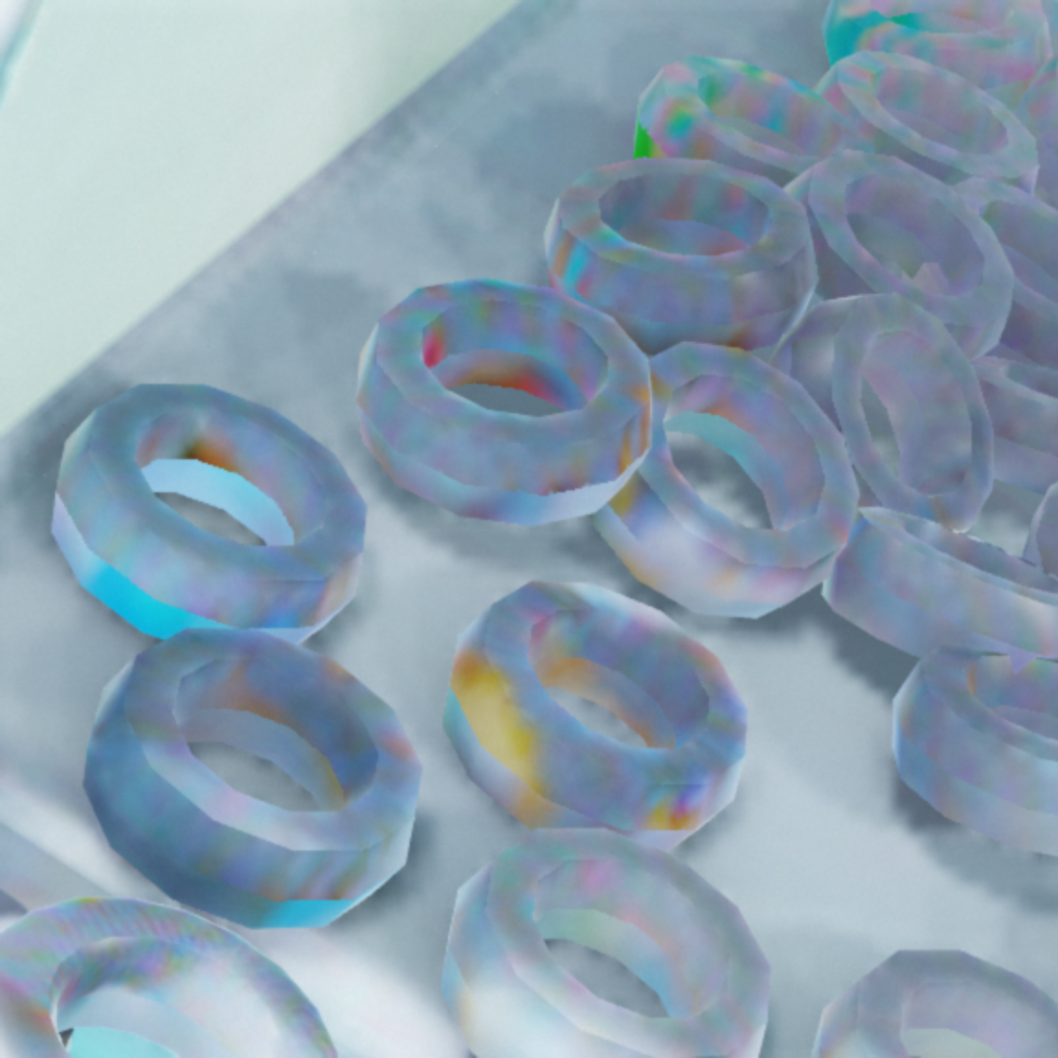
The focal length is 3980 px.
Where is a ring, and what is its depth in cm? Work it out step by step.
Pixel: (201, 695)
Edges: (93, 720), (411, 837)
Apparent span = √((411 - 93)² + (837 - 720)²) = 339 px
Physical span ≈ 3.3 cm
Distance from the camera = focal length · physical span / apparent span = 3980 · 3.3 / 339 = 38.7 cm
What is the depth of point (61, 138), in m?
0.38
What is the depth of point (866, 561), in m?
0.46
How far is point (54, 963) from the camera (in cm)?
36.2
